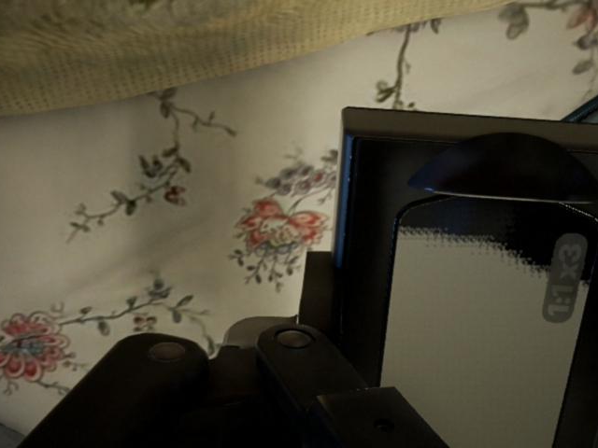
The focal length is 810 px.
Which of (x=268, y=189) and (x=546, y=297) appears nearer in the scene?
(x=546, y=297)

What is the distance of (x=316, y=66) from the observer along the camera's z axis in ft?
1.035

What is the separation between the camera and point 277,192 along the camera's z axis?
337 millimetres

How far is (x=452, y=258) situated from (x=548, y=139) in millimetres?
27

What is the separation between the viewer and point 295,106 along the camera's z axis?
32.7 cm

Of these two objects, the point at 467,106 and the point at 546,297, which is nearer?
the point at 546,297

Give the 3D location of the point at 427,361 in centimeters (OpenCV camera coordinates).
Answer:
(2.5, 2.7, 15.9)

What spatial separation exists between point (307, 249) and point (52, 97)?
0.124 m

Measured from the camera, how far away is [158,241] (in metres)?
0.333

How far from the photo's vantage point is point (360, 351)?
0.159m

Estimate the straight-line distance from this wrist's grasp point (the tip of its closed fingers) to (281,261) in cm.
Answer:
18.9

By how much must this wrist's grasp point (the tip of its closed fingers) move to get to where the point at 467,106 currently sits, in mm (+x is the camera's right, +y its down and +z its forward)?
(34, -65, 162)

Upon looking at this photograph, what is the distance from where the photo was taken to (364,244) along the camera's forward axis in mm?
149

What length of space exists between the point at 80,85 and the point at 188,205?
0.213 ft

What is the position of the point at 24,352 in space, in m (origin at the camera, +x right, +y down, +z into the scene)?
(-0.119, 0.056, 0.352)

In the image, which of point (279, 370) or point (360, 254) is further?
point (360, 254)

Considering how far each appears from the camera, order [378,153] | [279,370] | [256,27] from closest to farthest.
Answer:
[279,370] → [378,153] → [256,27]

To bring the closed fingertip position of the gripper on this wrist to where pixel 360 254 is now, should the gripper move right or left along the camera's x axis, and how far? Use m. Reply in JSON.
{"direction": "left", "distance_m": 0.025}

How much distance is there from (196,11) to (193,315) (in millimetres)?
146

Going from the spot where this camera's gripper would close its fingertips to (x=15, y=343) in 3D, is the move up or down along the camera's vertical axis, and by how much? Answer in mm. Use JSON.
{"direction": "down", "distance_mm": 34}

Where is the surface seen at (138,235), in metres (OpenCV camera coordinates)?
(-0.065, 0.005, 0.331)

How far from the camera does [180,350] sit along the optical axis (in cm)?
11.6

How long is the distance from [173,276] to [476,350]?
206 millimetres

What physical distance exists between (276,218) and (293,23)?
87 millimetres

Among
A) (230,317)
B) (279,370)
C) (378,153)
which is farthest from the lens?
(230,317)

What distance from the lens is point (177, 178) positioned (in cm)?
32.5

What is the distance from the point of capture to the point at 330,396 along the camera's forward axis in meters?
0.098
